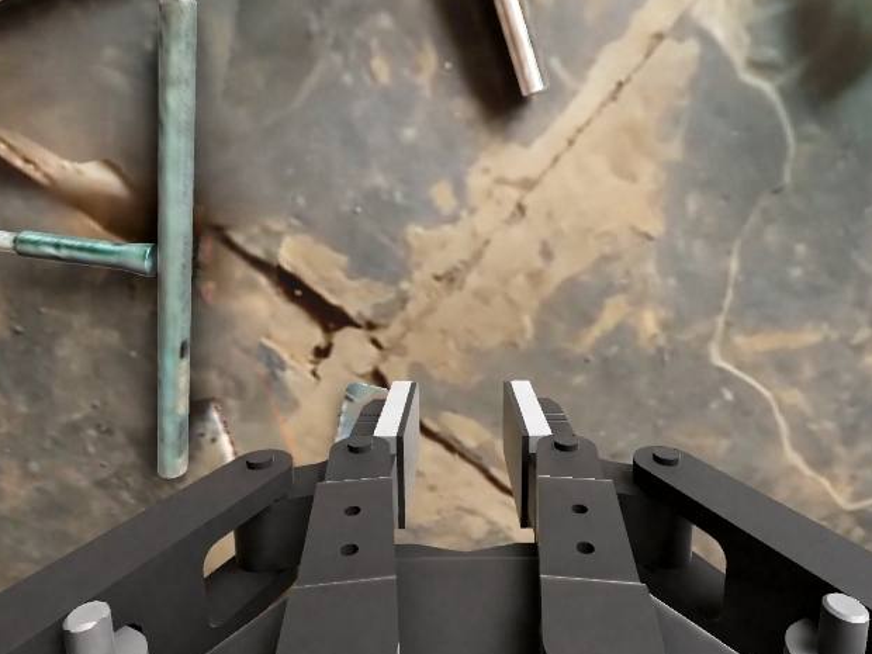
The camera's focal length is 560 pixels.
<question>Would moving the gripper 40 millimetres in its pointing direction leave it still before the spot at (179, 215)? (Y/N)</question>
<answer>Y</answer>
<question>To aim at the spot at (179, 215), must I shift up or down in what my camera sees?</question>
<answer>up</answer>
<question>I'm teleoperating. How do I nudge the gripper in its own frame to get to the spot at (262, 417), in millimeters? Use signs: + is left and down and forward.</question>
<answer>88, 38, 93</answer>
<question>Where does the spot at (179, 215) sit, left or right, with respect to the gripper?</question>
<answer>left</answer>
